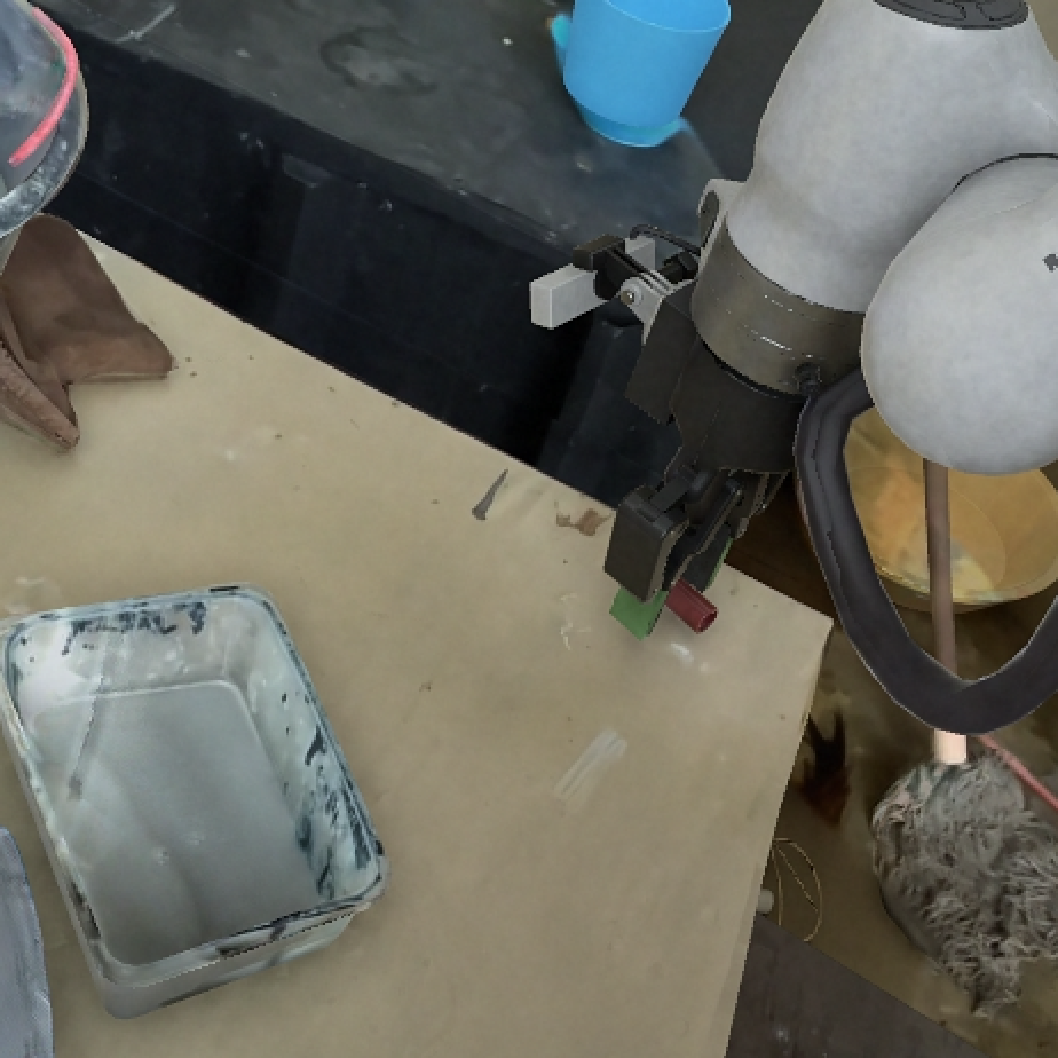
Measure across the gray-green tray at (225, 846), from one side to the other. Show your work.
Physical size ≈ 13.0 cm
Edges: (39, 829), (329, 722)
Size in pixels = √((329 − 39)² + (829 − 722)²) = 309 px
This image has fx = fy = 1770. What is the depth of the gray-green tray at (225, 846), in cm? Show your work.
Distance from the camera = focal length × physical size / size in pixels = 1770 × 13.0 / 309 = 74.5 cm
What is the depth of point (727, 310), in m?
0.754
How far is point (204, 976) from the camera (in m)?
0.694
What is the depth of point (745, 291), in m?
0.743
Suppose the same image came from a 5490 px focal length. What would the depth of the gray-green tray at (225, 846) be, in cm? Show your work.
Distance from the camera = focal length × physical size / size in pixels = 5490 × 13.0 / 309 = 231.0 cm
